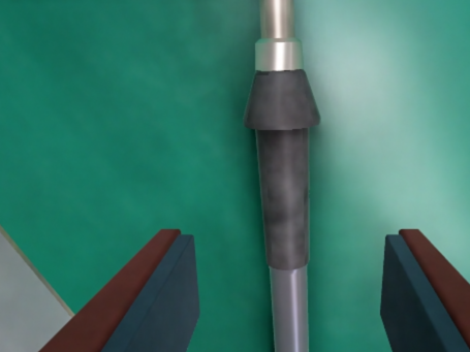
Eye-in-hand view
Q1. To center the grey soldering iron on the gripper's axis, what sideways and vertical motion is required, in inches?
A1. left: 0.2 inches; up: 1.3 inches

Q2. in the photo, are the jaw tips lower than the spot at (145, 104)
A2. yes

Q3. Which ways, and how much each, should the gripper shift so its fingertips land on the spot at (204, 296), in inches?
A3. left: 1.2 inches; down: 1.2 inches; forward: 1.8 inches

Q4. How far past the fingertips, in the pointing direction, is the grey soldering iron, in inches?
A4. 1.1 inches

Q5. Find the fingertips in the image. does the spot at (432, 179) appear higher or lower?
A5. higher

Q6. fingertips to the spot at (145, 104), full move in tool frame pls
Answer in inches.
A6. left: 1.7 inches; up: 1.2 inches; forward: 1.8 inches

